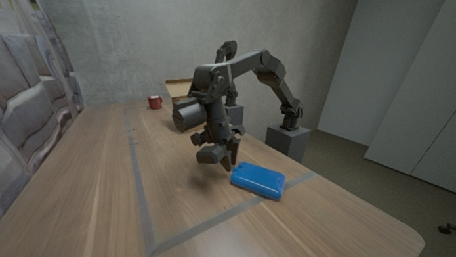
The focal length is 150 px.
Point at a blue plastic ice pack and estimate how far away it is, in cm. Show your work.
Position in the image: (269, 186)
Edges: (232, 170), (283, 187)
Size in pixels = √((283 - 232)² + (187 - 170)²) = 54 px
Real size ≈ 13.4 cm
Depth = focal length × real size / size in pixels = 150 × 13.4 / 54 = 37.2 cm
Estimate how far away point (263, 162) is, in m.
0.509
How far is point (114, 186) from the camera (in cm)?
41.6
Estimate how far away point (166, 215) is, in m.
0.337
